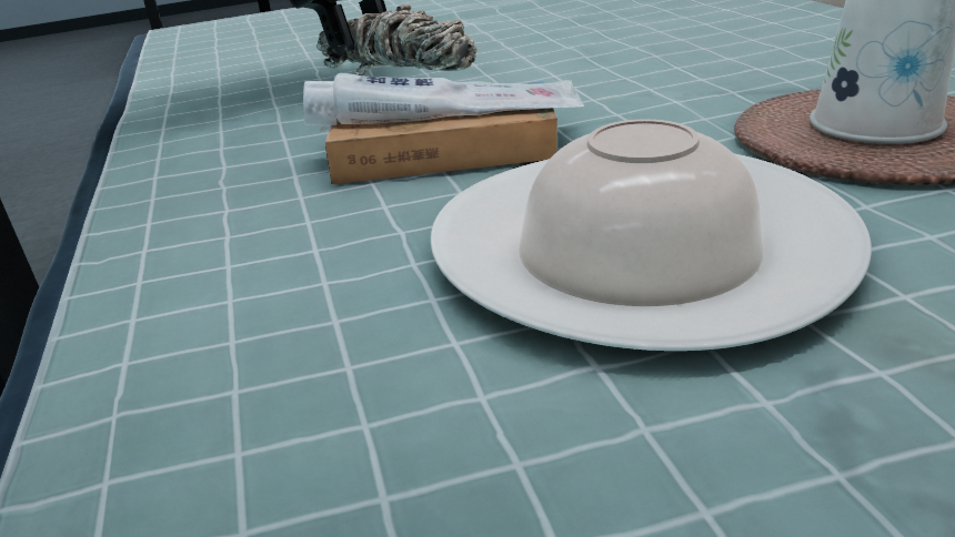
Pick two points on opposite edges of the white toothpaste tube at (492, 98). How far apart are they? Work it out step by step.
True span ~ 16.3 cm
Edge pixels: (334, 98), (580, 98)
Span in the image = 580 - 334 = 246 px
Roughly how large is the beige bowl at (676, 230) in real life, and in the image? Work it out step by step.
True span ~ 10.5 cm
Edge pixels: (524, 213), (760, 213)
Span in the image = 760 - 524 = 236 px
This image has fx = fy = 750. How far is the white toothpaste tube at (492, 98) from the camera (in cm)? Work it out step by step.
Distance from the camera = focal length * true span / span in the image = 750 * 16.3 / 246 = 49.7 cm
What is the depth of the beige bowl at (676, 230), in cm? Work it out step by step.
Distance from the camera = focal length * true span / span in the image = 750 * 10.5 / 236 = 33.4 cm
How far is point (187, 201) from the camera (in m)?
0.491
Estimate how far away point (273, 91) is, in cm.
69.4
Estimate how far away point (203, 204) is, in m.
0.485
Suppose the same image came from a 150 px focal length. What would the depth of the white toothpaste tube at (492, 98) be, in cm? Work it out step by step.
Distance from the camera = focal length * true span / span in the image = 150 * 16.3 / 246 = 9.9 cm
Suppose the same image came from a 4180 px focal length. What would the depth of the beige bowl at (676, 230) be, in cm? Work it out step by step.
Distance from the camera = focal length * true span / span in the image = 4180 * 10.5 / 236 = 186.0 cm
